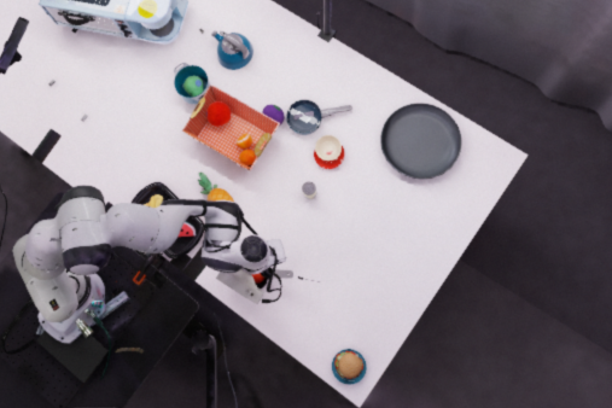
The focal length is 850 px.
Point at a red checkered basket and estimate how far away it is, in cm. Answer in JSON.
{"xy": [263, 126], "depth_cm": 273.2}
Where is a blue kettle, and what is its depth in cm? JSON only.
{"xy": [235, 63], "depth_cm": 282.4}
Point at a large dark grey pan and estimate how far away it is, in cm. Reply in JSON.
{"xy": [418, 144], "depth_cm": 265.8}
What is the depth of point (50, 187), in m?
3.66
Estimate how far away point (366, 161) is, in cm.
267.5
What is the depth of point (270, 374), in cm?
323.8
